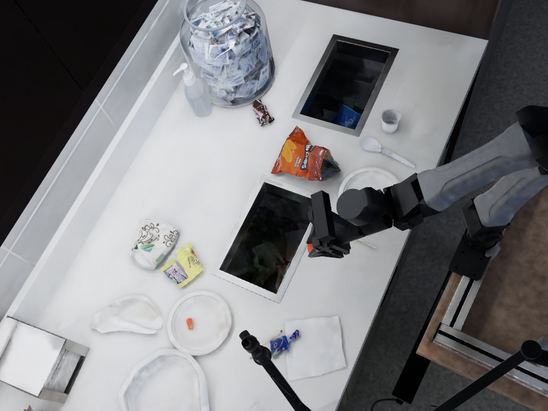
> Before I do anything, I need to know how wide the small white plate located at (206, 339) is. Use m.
0.15
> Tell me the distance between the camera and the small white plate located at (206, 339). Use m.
1.21
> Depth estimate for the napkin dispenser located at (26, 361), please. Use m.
1.16
